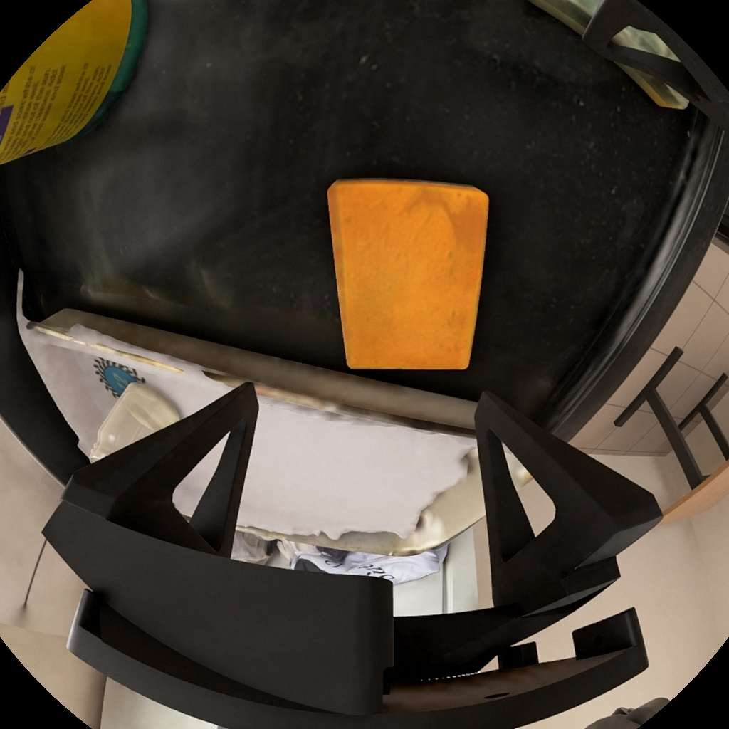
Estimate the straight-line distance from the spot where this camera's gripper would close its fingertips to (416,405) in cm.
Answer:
8.6

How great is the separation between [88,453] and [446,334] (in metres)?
0.402

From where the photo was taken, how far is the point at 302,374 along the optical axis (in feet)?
0.635

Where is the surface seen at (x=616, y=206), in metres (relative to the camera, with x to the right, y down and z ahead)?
(0.142, -0.089, 0.120)

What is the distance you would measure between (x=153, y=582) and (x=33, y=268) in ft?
1.047

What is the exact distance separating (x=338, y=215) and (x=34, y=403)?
0.389 m

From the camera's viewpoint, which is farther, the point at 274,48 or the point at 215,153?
the point at 215,153

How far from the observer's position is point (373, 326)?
162mm

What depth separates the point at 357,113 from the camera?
0.362ft

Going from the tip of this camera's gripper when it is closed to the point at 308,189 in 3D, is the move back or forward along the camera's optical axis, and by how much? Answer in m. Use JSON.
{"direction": "forward", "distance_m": 0.018}

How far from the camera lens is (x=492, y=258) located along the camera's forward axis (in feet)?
0.505

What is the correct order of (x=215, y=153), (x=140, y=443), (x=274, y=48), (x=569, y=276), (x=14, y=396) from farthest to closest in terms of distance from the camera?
(x=14, y=396) → (x=569, y=276) → (x=215, y=153) → (x=274, y=48) → (x=140, y=443)

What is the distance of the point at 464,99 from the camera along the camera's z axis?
0.101 meters

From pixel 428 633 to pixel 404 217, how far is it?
5.87 inches

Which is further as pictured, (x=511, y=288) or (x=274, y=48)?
(x=511, y=288)

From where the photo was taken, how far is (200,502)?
0.300 ft

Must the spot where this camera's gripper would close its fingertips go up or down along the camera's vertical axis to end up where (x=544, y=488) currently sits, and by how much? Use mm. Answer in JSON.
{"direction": "down", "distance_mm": 18}

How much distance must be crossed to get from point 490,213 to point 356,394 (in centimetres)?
12.8

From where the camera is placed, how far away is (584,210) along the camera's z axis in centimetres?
12.6

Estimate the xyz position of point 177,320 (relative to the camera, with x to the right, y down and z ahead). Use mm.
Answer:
(-133, -31, 195)

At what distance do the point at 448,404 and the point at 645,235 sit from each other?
17.7 cm

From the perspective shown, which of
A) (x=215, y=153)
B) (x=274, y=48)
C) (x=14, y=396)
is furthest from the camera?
(x=14, y=396)

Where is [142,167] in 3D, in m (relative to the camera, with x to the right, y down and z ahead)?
(-0.127, -0.113, 0.122)

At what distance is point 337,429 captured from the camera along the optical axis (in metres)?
0.235

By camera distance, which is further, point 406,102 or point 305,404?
point 305,404

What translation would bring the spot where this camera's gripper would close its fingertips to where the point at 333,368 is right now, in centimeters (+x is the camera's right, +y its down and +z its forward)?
(-2.3, -1.1, 9.7)

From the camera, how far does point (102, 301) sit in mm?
185
